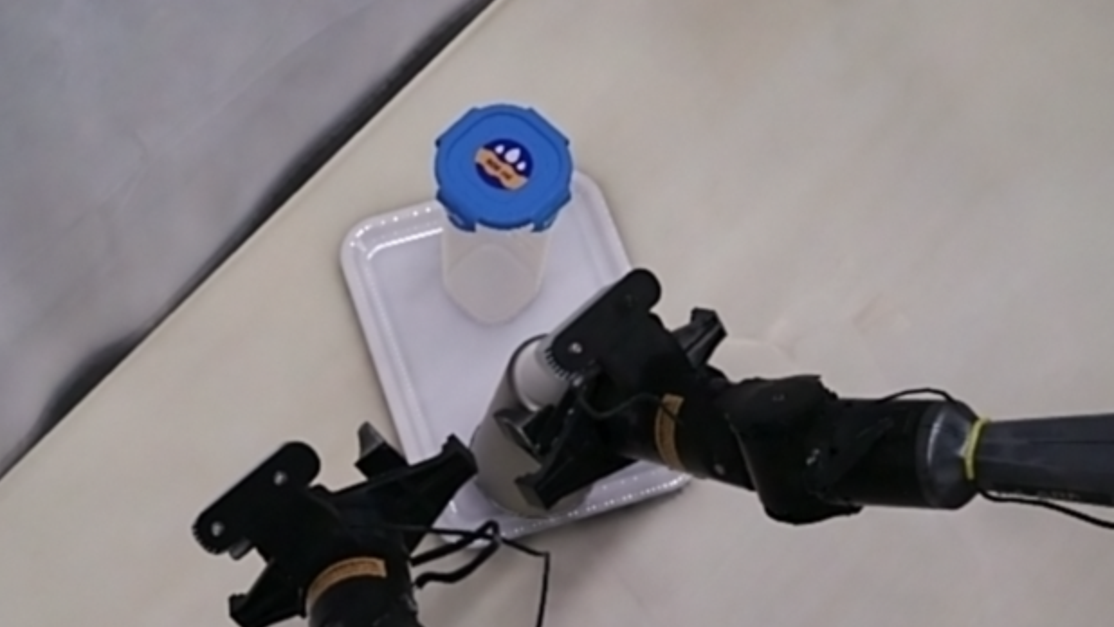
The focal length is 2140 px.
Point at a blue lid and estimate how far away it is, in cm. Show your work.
Pixel: (521, 182)
Edges: (434, 167), (572, 167)
Size in pixels = 572 - 434 = 138 px
Actual size ~ 8.7 cm
Depth = focal length * actual size / size in pixels = 2140 * 8.7 / 138 = 134.9 cm
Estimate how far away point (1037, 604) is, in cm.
143.2
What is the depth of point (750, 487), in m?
1.17
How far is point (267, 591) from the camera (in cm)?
121.2
